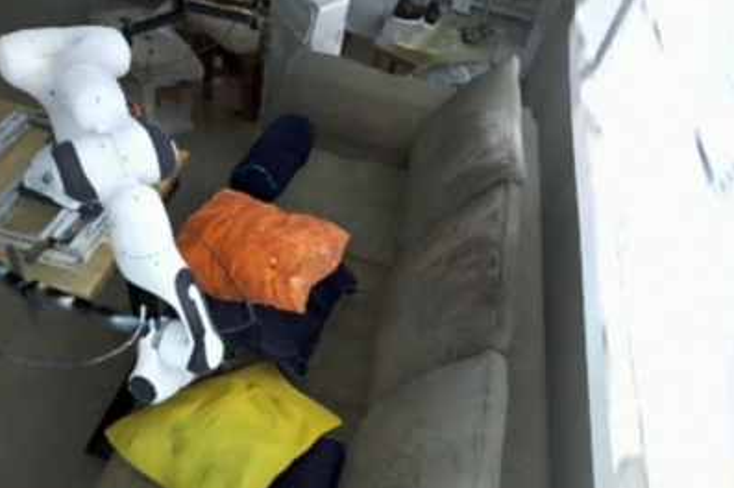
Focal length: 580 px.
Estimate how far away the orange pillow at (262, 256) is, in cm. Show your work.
Actual span ≈ 37.7 cm
Endpoints: (181, 229), (324, 277)
Apparent span = √((324 − 181)² + (277 − 229)²) = 151 px
Distance from the camera = focal length × actual span ÷ apparent span = 580 × 37.7 ÷ 151 = 144.8 cm
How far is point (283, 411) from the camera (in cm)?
131.1
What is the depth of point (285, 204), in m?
2.013
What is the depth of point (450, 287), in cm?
139.8
